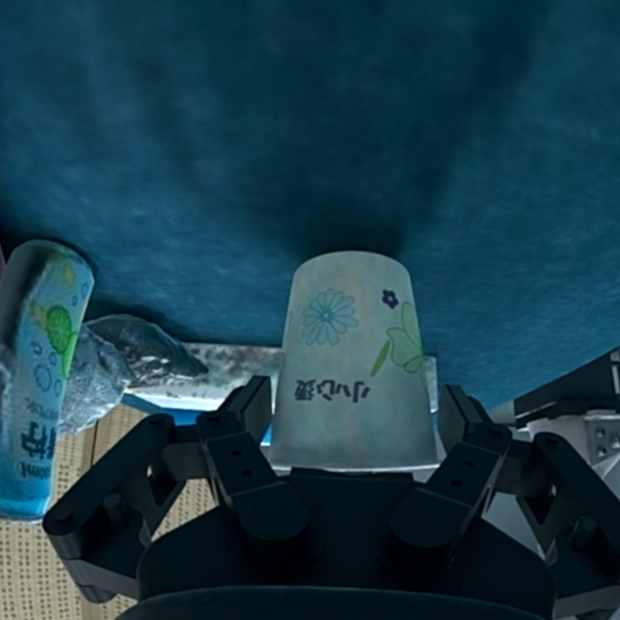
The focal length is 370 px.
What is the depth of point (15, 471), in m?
0.11
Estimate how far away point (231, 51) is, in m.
0.07
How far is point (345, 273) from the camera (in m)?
0.14
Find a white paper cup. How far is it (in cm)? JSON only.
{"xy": [356, 388], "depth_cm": 12.0}
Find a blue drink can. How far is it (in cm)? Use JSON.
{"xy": [47, 307], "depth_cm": 13.5}
